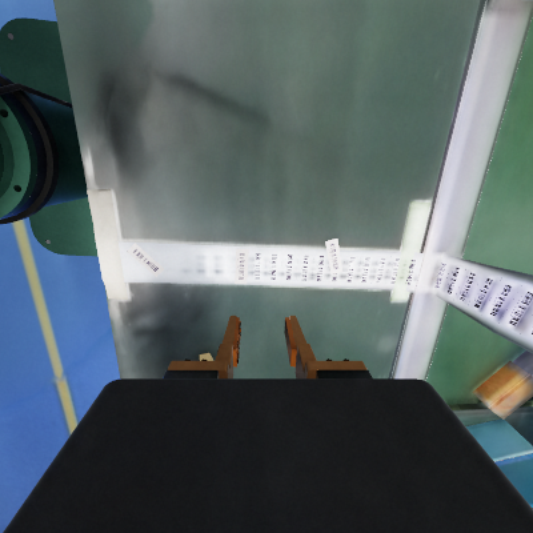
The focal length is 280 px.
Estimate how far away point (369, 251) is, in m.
0.256
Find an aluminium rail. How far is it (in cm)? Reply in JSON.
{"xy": [459, 204], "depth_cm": 24.2}
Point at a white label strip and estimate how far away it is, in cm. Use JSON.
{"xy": [532, 320], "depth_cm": 18.5}
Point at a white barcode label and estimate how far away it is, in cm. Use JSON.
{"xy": [145, 259], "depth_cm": 24.2}
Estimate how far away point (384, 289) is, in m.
0.271
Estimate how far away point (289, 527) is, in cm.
6.7
